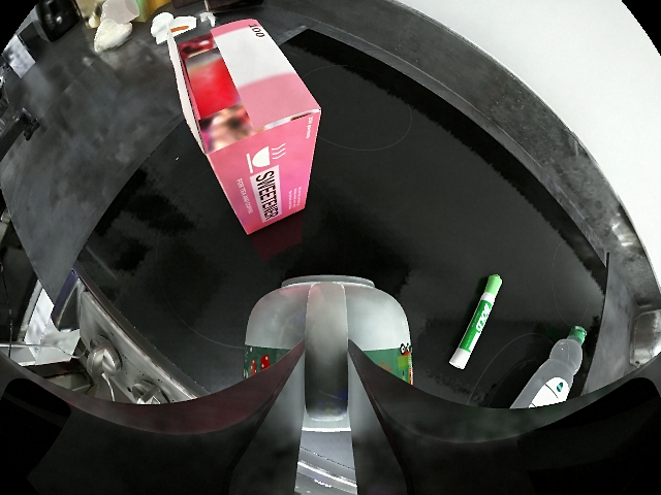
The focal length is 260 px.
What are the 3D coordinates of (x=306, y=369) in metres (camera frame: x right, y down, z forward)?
(-0.009, 0.046, 0.091)

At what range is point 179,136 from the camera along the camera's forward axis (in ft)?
0.90

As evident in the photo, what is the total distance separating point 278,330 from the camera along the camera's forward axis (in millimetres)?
136

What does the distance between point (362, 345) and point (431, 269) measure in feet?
0.59

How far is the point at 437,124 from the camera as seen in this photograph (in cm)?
33.6

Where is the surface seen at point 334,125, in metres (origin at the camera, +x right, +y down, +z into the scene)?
(0.005, -0.154, 0.306)

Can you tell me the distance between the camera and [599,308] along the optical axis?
32.2 cm

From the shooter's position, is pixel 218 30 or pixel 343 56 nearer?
pixel 218 30

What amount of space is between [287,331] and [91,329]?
0.29 meters

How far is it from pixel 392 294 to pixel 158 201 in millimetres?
280

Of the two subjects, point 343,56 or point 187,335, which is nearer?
point 187,335

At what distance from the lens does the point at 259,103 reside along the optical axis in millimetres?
125

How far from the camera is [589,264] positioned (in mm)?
338

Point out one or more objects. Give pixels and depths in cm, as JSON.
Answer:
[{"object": "pink sweetener box", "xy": [265, 188], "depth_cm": 18.7}, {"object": "stove knob", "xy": [99, 345], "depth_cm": 19.4}]

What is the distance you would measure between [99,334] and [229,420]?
1.081ft

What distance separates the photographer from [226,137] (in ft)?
0.40

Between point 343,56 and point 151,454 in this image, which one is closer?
point 151,454

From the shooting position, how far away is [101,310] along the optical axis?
0.21 m
